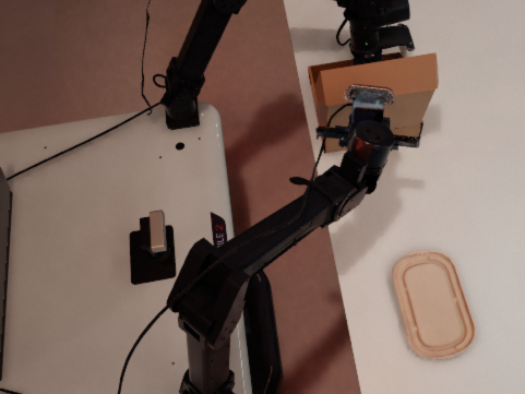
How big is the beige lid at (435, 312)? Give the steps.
Physical size ≈ 20.3 cm
Edges: (420, 249), (447, 357)
Apparent size = √((447 − 420)² + (357 − 249)²) = 111 px
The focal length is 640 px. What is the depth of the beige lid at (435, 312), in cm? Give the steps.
Depth = focal length × physical size / apparent size = 640 × 20.3 / 111 = 117.0 cm
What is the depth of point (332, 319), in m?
1.934
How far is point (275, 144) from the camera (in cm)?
222.7
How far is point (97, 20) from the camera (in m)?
2.505
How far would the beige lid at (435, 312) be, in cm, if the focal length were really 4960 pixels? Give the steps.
Depth = focal length × physical size / apparent size = 4960 × 20.3 / 111 = 907.1 cm
